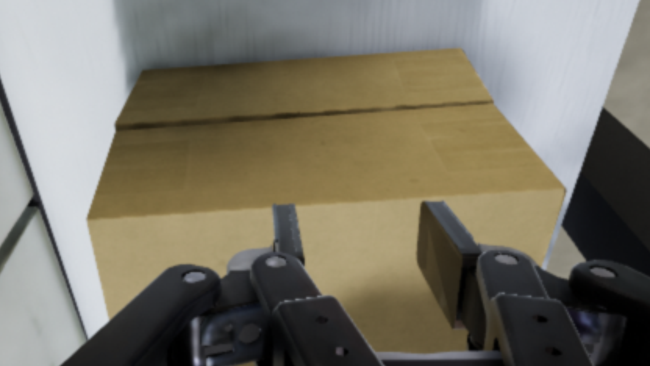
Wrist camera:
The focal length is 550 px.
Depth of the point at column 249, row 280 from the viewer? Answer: approx. 12.7 centimeters
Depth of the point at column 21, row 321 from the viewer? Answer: approx. 38.6 centimeters
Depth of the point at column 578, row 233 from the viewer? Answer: approx. 84.6 centimeters
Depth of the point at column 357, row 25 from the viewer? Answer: approx. 36.8 centimeters
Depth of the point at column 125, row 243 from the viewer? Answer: approx. 25.2 centimeters
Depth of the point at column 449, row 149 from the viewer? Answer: approx. 28.7 centimeters
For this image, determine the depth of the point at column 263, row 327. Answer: approx. 12.0 centimeters
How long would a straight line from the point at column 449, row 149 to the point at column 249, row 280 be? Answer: approx. 18.3 centimeters
